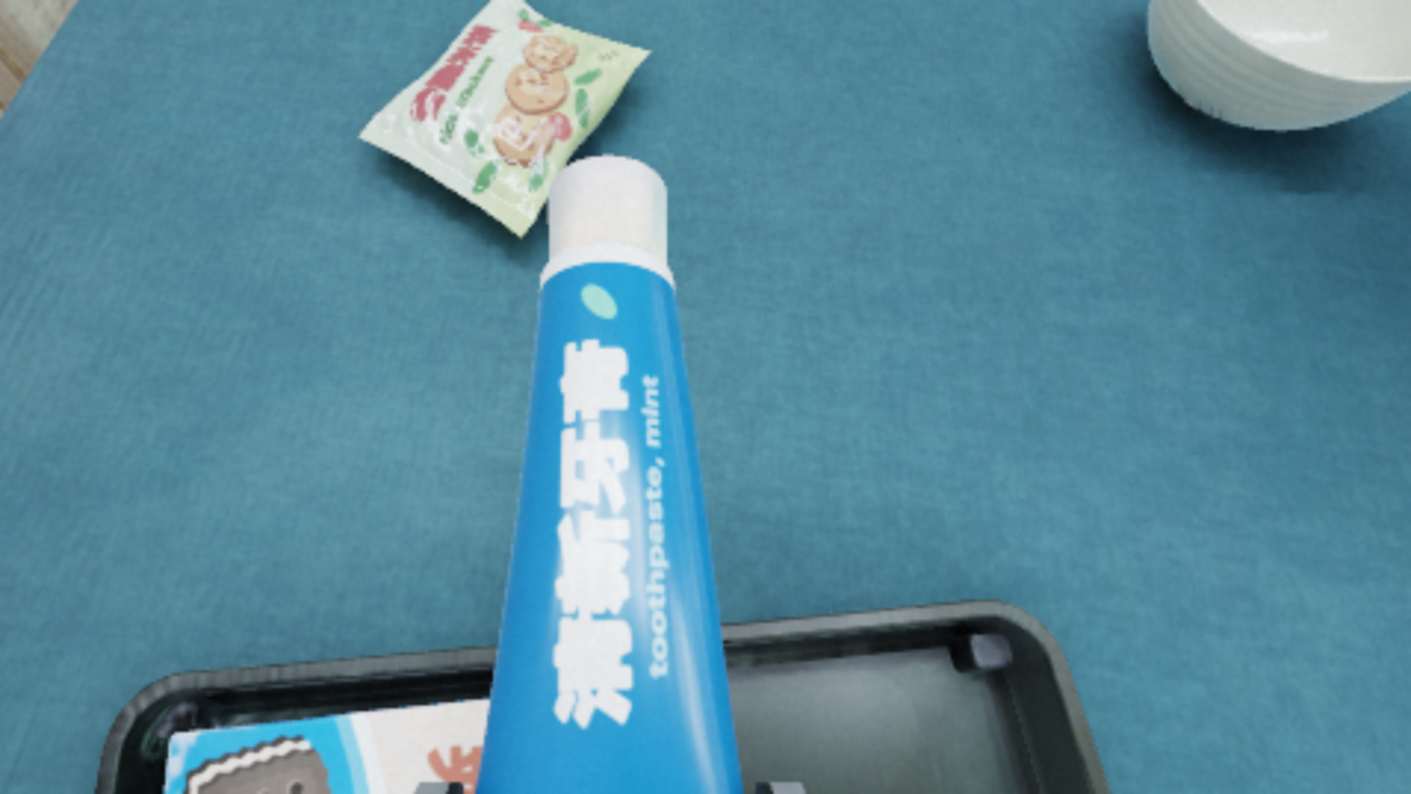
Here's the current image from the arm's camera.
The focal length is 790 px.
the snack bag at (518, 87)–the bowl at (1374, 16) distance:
15.4 inches
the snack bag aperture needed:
2.9 inches
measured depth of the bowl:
14.3 inches
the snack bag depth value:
13.4 inches
